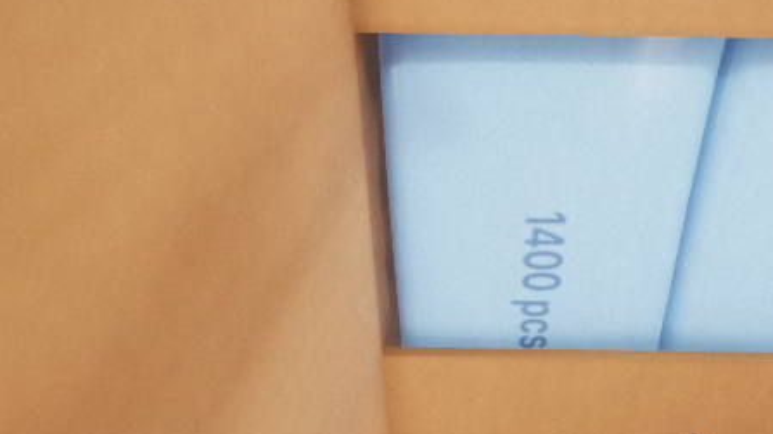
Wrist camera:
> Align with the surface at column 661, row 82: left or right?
right
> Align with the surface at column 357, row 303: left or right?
left
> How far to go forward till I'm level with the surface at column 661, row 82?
about 7.2 cm
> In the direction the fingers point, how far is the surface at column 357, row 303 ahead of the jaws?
about 5.0 cm
